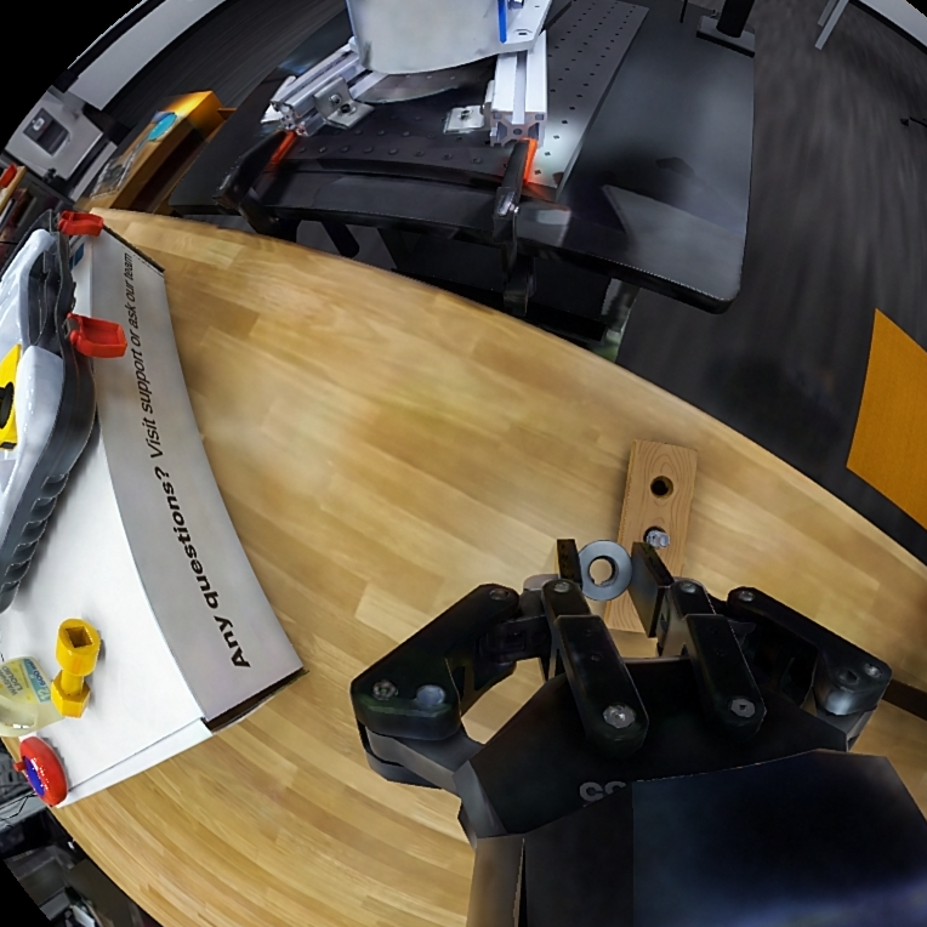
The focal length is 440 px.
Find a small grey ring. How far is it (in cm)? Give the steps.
Pixel: (625, 575)
Edge pixels: (603, 539), (609, 600)
Size in the image = sqrt((609 - 603)^2 + (600 - 539)^2) = 61 px
Physical size ≈ 2.4 cm
Distance = focal length * physical size / size in the image = 440 * 2.4 / 61 = 17.3 cm
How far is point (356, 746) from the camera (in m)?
0.264
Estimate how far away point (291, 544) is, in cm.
27.3
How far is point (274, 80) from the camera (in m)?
0.297
